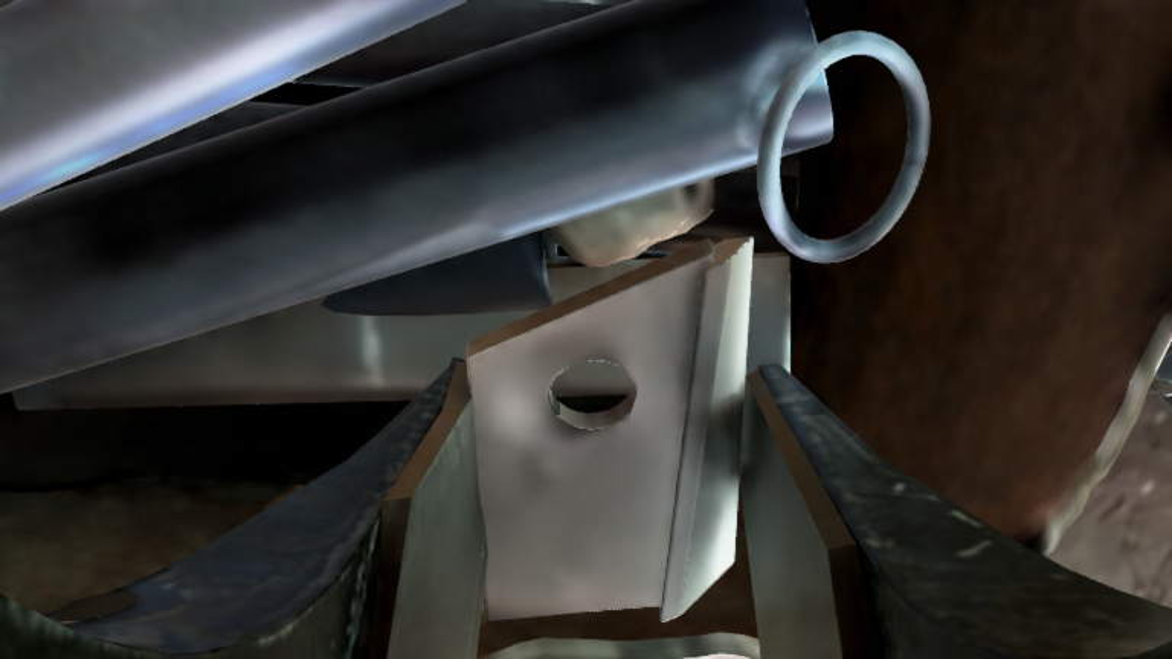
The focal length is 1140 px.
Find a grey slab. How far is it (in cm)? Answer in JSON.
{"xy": [579, 525], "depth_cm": 14.0}
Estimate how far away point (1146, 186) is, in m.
0.19
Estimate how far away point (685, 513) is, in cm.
13.8
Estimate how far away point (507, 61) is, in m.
0.19
